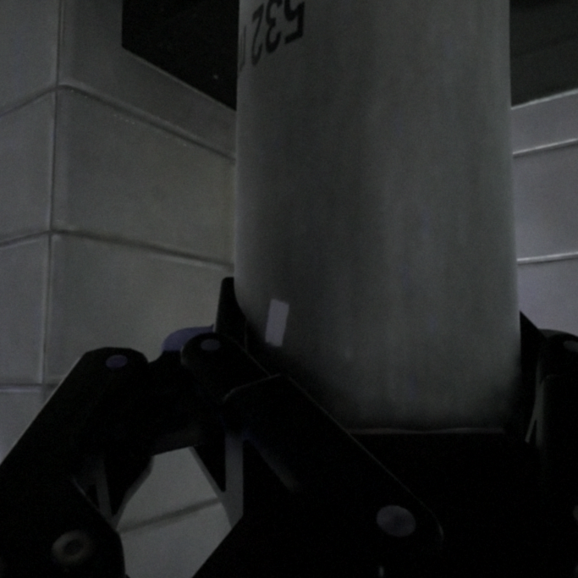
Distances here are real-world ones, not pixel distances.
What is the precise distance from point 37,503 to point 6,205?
25.6 cm

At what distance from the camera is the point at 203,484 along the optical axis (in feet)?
1.07

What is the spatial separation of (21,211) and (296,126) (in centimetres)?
21.2

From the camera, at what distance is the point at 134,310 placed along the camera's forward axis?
0.29 meters

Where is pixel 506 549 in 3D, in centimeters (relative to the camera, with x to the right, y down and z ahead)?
(2.9, 3.5, 7.4)

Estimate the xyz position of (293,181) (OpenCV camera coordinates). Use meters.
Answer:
(0.001, -0.024, 0.120)

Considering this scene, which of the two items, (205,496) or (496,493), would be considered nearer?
(496,493)

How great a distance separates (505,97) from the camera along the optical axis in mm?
124

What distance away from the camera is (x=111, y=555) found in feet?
0.22

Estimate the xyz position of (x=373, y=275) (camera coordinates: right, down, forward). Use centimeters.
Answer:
(1.7, -0.3, 11.0)

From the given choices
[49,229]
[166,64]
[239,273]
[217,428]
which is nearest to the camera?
[217,428]

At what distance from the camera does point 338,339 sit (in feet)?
0.37

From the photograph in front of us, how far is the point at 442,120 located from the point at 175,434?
0.277 ft

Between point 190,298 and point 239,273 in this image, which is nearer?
point 239,273

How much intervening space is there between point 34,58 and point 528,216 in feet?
1.04

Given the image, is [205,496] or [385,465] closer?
[385,465]

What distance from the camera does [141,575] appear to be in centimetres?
28.2

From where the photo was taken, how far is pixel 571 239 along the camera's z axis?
356 millimetres

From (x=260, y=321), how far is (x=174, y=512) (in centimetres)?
22.4

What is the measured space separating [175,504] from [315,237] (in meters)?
0.24

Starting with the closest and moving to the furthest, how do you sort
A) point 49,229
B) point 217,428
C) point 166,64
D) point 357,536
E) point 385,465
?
point 357,536 < point 385,465 < point 217,428 < point 49,229 < point 166,64

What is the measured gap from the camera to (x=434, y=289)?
4.27 inches

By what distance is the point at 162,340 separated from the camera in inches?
12.14
